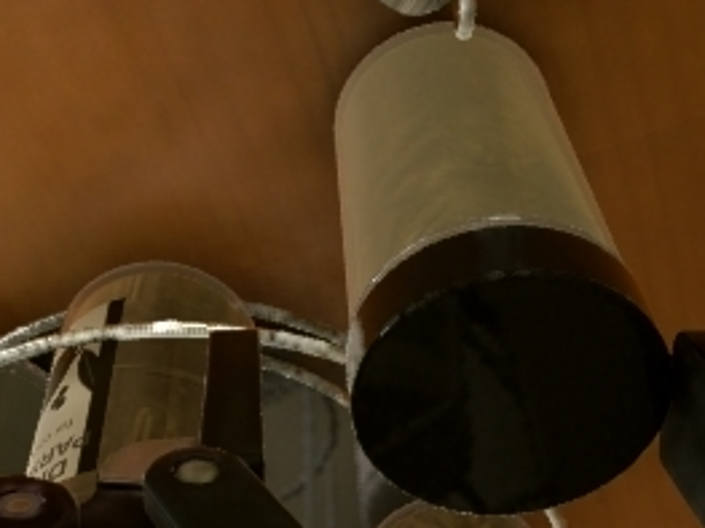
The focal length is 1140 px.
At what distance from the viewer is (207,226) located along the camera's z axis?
0.251 meters

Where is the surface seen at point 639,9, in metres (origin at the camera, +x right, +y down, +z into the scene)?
(0.055, -0.049, 0.230)

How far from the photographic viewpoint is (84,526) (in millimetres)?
118

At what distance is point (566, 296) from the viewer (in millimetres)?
154

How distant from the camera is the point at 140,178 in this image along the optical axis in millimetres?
244

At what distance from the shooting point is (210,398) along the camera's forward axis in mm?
142

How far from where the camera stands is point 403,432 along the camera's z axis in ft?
0.543

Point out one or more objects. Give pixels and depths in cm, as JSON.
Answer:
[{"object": "glass jar", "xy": [475, 154], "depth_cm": 18.1}]

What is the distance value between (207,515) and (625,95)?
15.7 centimetres

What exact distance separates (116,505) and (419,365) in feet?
0.170

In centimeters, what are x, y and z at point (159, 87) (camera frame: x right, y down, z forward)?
(-4.0, -3.6, 23.2)

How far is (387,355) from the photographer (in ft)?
0.517

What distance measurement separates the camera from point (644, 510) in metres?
0.306

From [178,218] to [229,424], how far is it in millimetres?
120

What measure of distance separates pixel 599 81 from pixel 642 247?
0.140 ft
